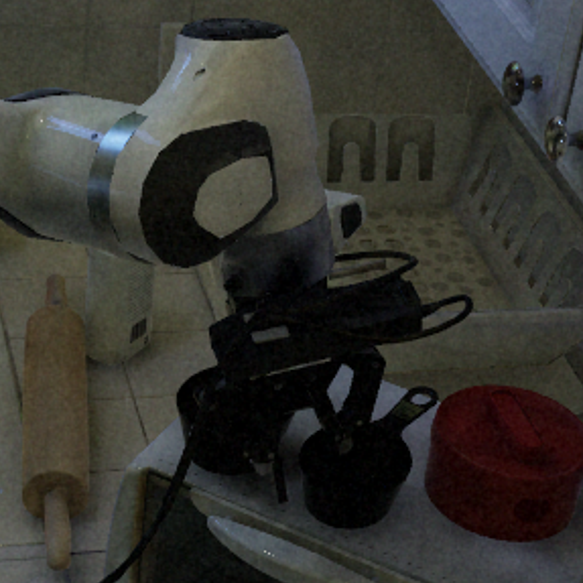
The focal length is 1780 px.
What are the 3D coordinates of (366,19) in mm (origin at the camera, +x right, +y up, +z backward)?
(84, 302, -1999)

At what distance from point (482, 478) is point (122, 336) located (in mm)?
588

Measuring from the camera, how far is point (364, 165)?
210.3 cm

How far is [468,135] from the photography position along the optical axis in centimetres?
210.5

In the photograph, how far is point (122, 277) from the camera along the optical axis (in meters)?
1.744

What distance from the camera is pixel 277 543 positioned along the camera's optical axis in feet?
4.213

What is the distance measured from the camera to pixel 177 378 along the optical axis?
5.885 feet

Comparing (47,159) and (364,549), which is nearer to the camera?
(47,159)

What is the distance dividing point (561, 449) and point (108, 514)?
467 millimetres

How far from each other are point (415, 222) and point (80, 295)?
41.8 centimetres

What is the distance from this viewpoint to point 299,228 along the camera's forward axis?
1173 mm

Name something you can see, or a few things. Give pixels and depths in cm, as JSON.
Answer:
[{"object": "red round container", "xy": [523, 470], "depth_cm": 129.8}, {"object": "white dish rack", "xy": [500, 340], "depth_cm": 178.2}, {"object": "wooden rolling pin", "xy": [57, 384], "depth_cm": 166.3}]

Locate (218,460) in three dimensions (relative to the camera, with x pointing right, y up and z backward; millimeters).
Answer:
(-55, -126, -1329)

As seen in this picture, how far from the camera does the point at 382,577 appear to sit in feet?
4.181

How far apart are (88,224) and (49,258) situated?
2.800 ft

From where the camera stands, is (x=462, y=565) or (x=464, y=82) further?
(x=464, y=82)

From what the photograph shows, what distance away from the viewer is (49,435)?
5.240 feet

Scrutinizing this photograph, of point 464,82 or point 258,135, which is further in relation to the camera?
point 464,82
